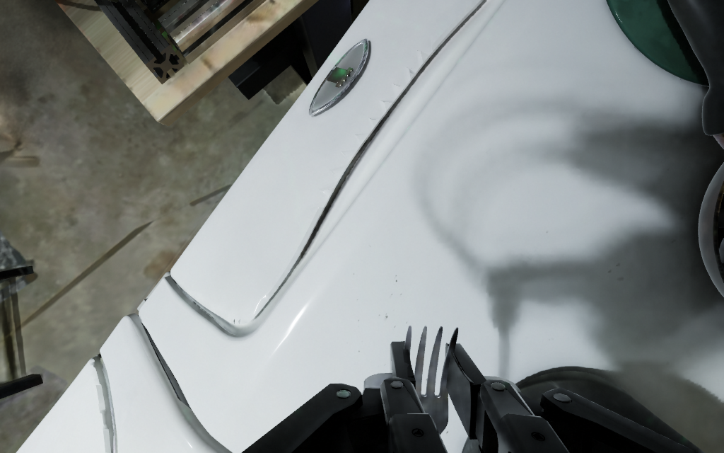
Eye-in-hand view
### I'm aiming for the white panel seen at <234, 250>: left or right from here?
left

### Where does the white panel seen at <234, 250> lie vertically with respect to the gripper's line of approach, according to the wrist camera?
up by 2.4 centimetres

### What's the approach distance from the fingertips to the white panel seen at <234, 250>?
18.3 centimetres

